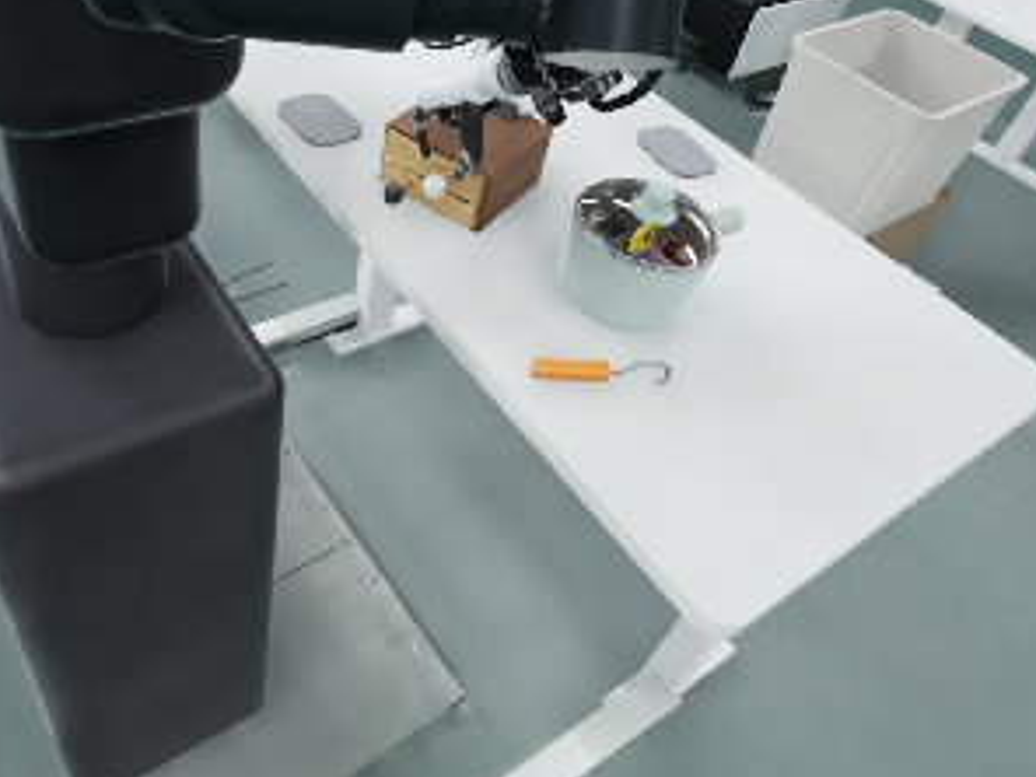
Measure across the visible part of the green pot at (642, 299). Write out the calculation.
Real span ≈ 14.3 cm
Edges: (563, 248), (688, 303)
Span in pixels = √((688 − 563)² + (303 − 248)²) = 137 px
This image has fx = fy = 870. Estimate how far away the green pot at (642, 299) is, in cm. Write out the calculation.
Distance from the camera = focal length × real span ÷ span in pixels = 870 × 14.3 ÷ 137 = 90.8 cm
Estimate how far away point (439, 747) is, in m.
1.433
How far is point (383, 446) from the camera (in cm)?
185.9
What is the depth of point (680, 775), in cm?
145.5
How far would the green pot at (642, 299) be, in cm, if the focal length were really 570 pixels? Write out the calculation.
Distance from the camera = focal length × real span ÷ span in pixels = 570 × 14.3 ÷ 137 = 59.5 cm
